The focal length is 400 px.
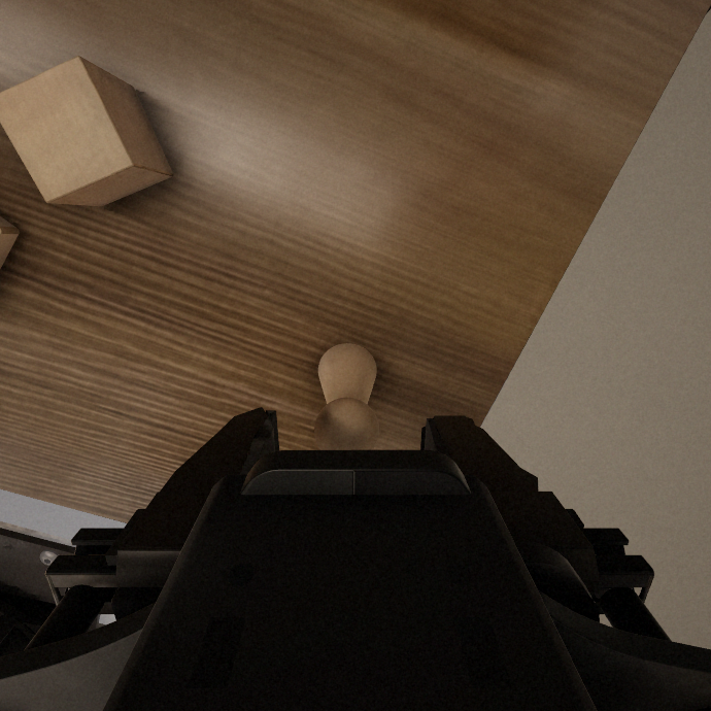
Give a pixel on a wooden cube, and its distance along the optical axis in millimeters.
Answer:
[75,126], 113 millimeters

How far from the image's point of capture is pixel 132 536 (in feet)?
0.20

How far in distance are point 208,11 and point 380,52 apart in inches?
2.22

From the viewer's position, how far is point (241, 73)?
13.5 centimetres

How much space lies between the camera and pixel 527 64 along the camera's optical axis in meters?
0.14

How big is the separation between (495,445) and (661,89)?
0.14 metres

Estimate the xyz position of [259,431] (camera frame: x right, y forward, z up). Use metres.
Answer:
(-0.023, 0.094, -0.018)

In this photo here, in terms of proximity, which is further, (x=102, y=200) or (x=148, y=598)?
(x=102, y=200)

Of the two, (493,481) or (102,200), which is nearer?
(493,481)

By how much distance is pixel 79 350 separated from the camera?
16.6 cm

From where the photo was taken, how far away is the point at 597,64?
0.445ft

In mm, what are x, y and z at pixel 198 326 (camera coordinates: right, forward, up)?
(-65, 163, 12)

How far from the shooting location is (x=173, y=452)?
0.18m

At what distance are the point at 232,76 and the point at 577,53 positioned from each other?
11.5 cm

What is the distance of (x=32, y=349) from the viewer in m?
0.17

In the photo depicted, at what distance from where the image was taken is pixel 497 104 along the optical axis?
0.456ft

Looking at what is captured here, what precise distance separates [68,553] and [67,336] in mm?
129
